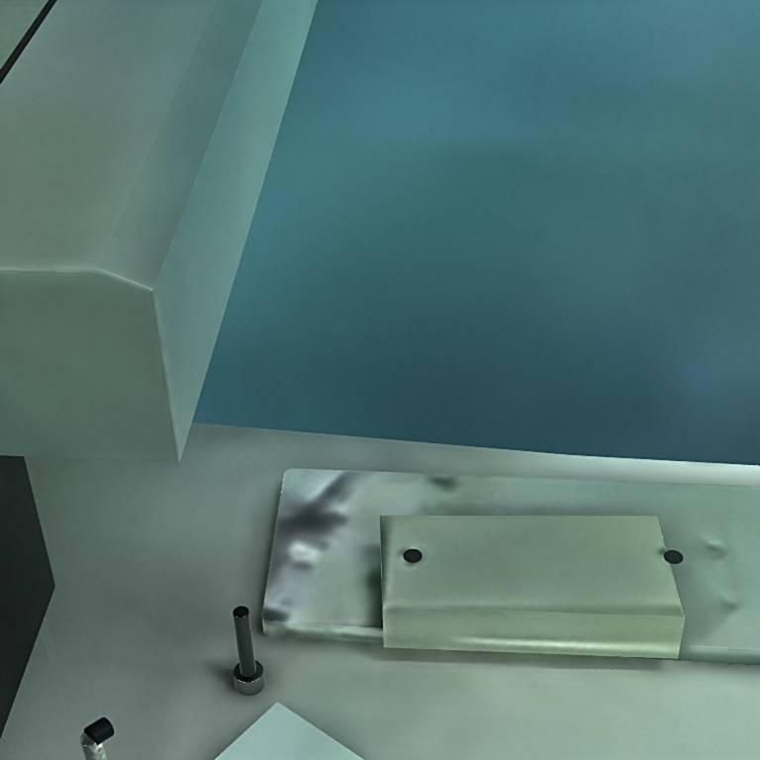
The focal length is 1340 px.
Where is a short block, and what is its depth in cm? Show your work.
Pixel: (620, 607)
Endpoints: (381, 587), (675, 587)
Span in the image = 675 - 381 = 294 px
Actual span ≈ 10.7 cm
Distance from the camera = focal length · actual span / span in the image = 1340 · 10.7 / 294 = 48.8 cm
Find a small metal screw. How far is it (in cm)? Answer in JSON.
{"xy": [252, 680], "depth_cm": 48.7}
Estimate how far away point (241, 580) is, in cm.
53.8
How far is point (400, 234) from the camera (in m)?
1.137
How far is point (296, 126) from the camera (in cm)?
107.8
